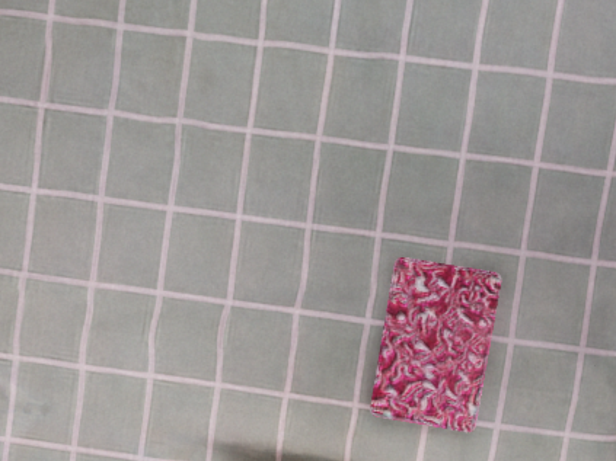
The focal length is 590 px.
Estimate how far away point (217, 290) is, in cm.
32.1
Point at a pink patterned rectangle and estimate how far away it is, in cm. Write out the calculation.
Position in the image: (443, 316)
Edges: (421, 424), (449, 264)
Size in the image = √((449 - 421)² + (424 - 264)²) = 162 px
Actual size ≈ 8.6 cm
Depth = focal length · actual size / size in the image = 590 · 8.6 / 162 = 31.3 cm
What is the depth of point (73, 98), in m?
0.319
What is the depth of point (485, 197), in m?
0.310
